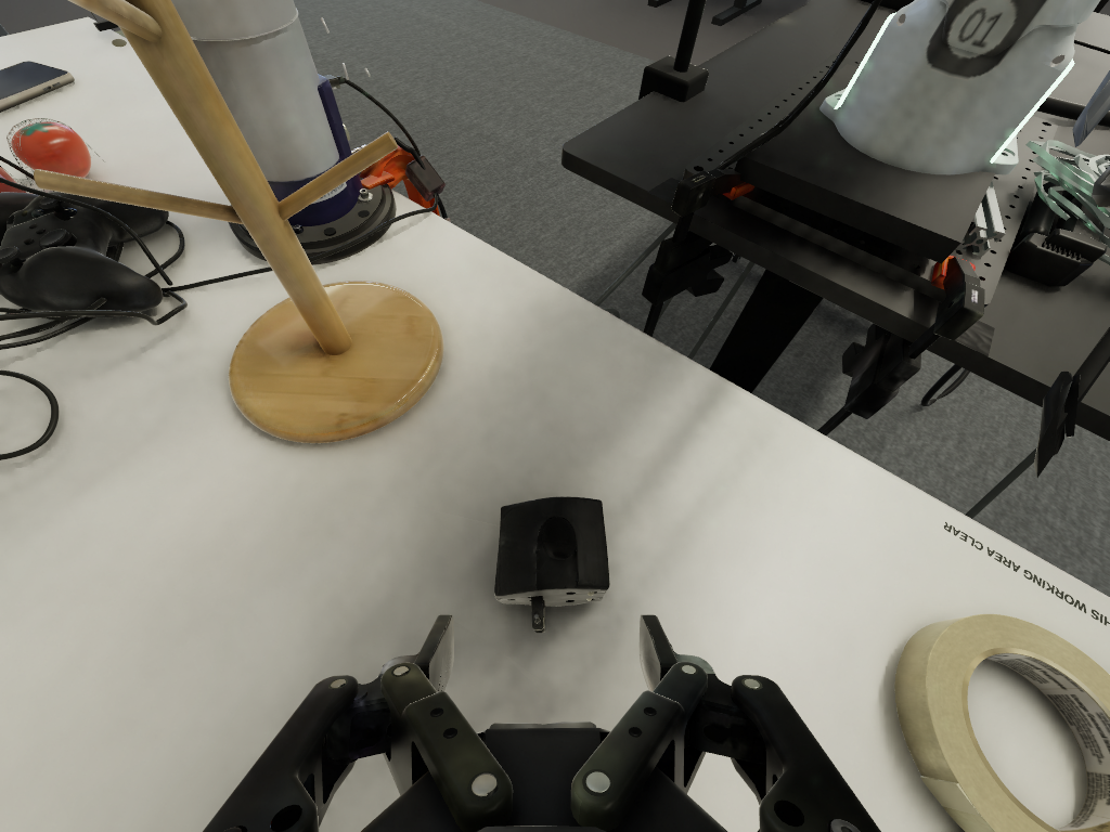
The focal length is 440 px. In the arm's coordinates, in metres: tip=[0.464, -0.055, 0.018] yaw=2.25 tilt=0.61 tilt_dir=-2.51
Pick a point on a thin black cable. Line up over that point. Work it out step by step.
Thin black cable: at (78, 312)
Going straight down, the gripper lands at: (546, 641)
Gap right in the image ~ -0.328 m
Gap up in the image ~ 0.197 m
Image right, in the arm's axes = (cos(yaw), sin(yaw)) = (cos(2.25), sin(2.25)) = (-0.628, 0.778)
Image up, in the arm's axes = (-sin(yaw), cos(yaw)) = (-0.778, -0.628)
Move = gap right * image right + gap up * image up = -0.328 * (-0.628, 0.778) + 0.197 * (-0.778, -0.628) = (0.053, -0.379) m
Goal = tip + move = (0.464, -0.055) + (0.053, -0.379) = (0.517, -0.434) m
Length of the move = sqrt(0.053**2 + (-0.379)**2) = 0.383 m
Lined up already (within 0.02 m)? 0.383 >= 0.02, so no
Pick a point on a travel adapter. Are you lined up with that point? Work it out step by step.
Travel adapter: at (538, 549)
Going straight down, the gripper lands at: (546, 641)
Gap right in the image ~ -0.005 m
Gap up in the image ~ 0.040 m
Image right, in the arm's axes = (cos(yaw), sin(yaw)) = (cos(2.25), sin(2.25)) = (-0.628, 0.778)
Image up, in the arm's axes = (-sin(yaw), cos(yaw)) = (-0.778, -0.628)
Move = gap right * image right + gap up * image up = -0.005 * (-0.628, 0.778) + 0.040 * (-0.778, -0.628) = (-0.028, -0.029) m
Goal = tip + move = (0.464, -0.055) + (-0.028, -0.029) = (0.436, -0.084) m
Length of the move = sqrt((-0.028)**2 + (-0.029)**2) = 0.040 m
Lined up (within 0.02 m)? 0.040 >= 0.02, so no
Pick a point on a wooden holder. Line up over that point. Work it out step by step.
Wooden holder: at (369, 369)
Going straight down, the gripper lands at: (546, 641)
Gap right in the image ~ -0.140 m
Gap up in the image ~ 0.186 m
Image right, in the arm's axes = (cos(yaw), sin(yaw)) = (cos(2.25), sin(2.25)) = (-0.628, 0.778)
Image up, in the arm's axes = (-sin(yaw), cos(yaw)) = (-0.778, -0.628)
Move = gap right * image right + gap up * image up = -0.140 * (-0.628, 0.778) + 0.186 * (-0.778, -0.628) = (-0.057, -0.226) m
Goal = tip + move = (0.464, -0.055) + (-0.057, -0.226) = (0.407, -0.281) m
Length of the move = sqrt((-0.057)**2 + (-0.226)**2) = 0.233 m
Lined up already (within 0.02 m)? 0.233 >= 0.02, so no
